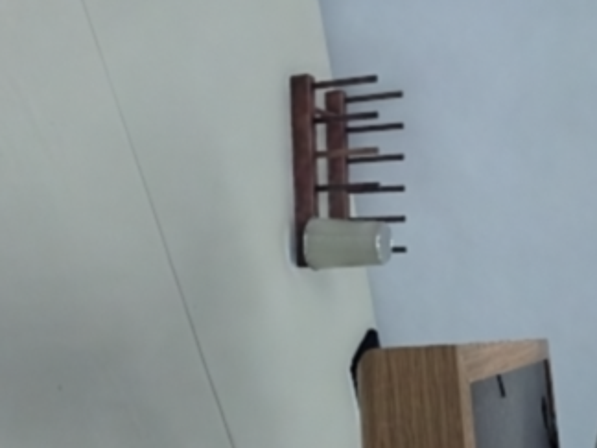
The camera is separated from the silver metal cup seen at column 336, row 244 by 63.5 cm.
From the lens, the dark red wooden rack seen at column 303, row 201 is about 68.0 cm away.
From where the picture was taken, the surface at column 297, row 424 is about 68.2 cm away.
